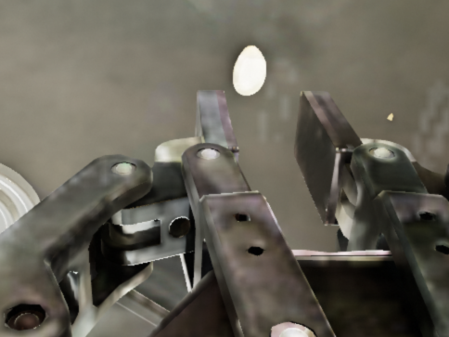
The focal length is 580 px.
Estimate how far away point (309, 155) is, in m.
0.156
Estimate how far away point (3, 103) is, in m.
0.217
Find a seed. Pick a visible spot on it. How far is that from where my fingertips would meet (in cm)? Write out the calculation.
Where the fingertips would meet: pixel (258, 123), depth ~ 17.0 cm
Seed: pixel (250, 62), depth ~ 20.7 cm
Ahead = object depth - fingertip depth = 20.7 - 17.0 = 3.7 cm
Right of the fingertips ~ 0.3 cm
Down from the fingertips ~ -2.5 cm
Total distance = sqrt(ahead**2 + right**2 + down**2) = sqrt(3.7**2 + 0.3**2 + (-2.5)**2) = 4.5 cm
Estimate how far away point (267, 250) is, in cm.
8.9
